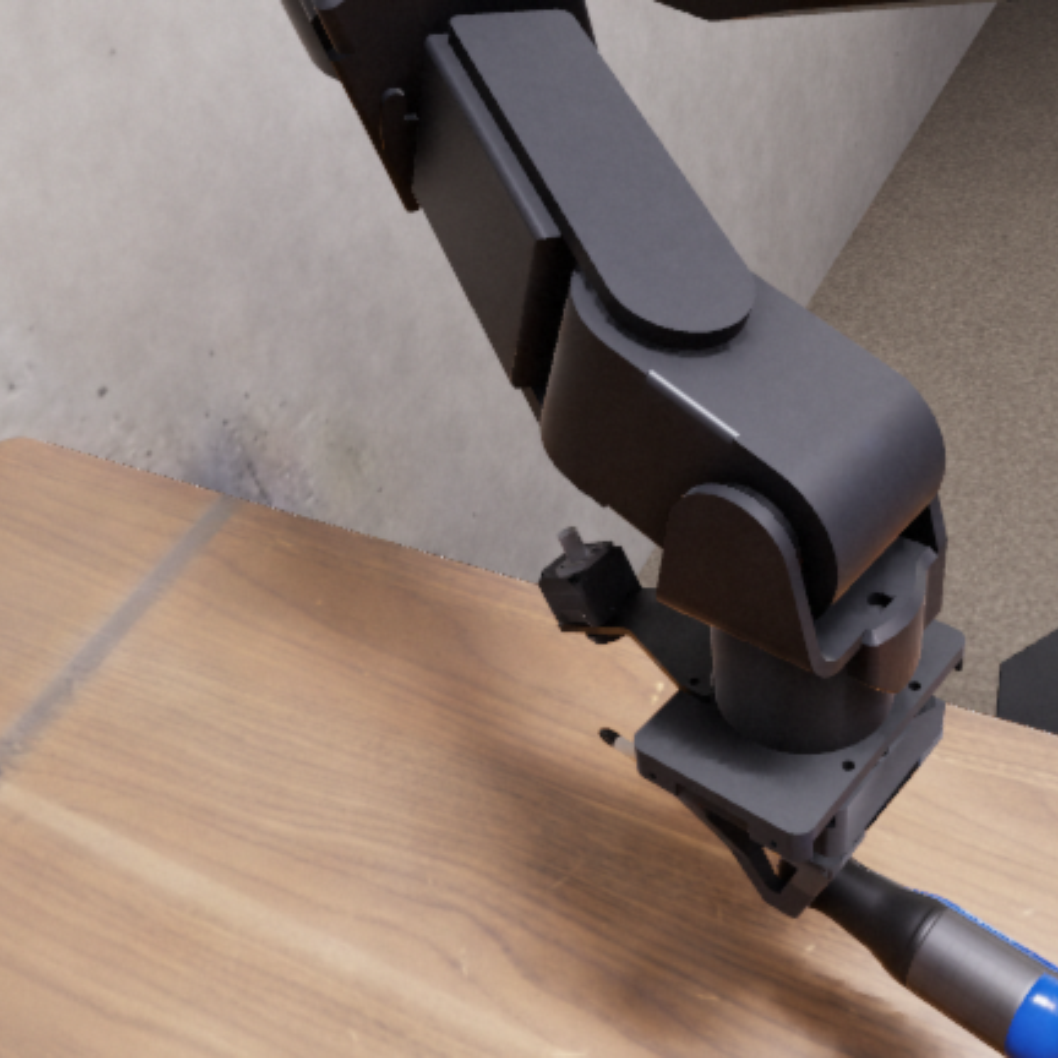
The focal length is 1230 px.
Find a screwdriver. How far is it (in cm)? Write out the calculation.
Location: (993, 1005)
Endpoints: (926, 1003), (983, 921)
Span in pixels = √((983 − 926)² + (1003 − 921)²) = 100 px
Actual span ≈ 3.3 cm
Depth = focal length × actual span ÷ span in pixels = 1230 × 3.3 ÷ 100 = 40.6 cm
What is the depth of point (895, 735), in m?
0.381
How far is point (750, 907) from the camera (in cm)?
52.3
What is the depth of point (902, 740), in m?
0.396
